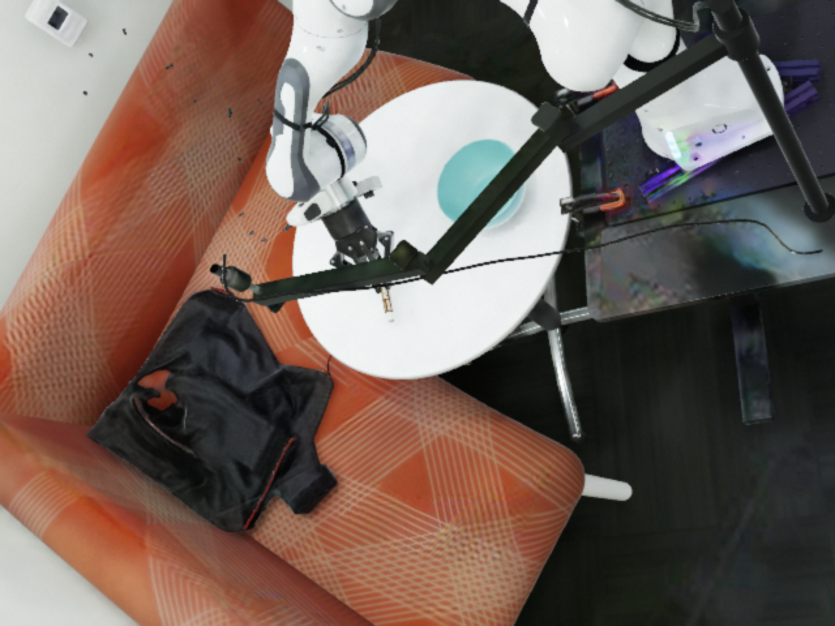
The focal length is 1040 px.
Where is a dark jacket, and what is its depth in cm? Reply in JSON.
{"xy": [204, 401], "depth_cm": 233.9}
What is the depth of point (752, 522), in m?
2.212
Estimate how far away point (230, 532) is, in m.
2.213
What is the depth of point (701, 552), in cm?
224.0
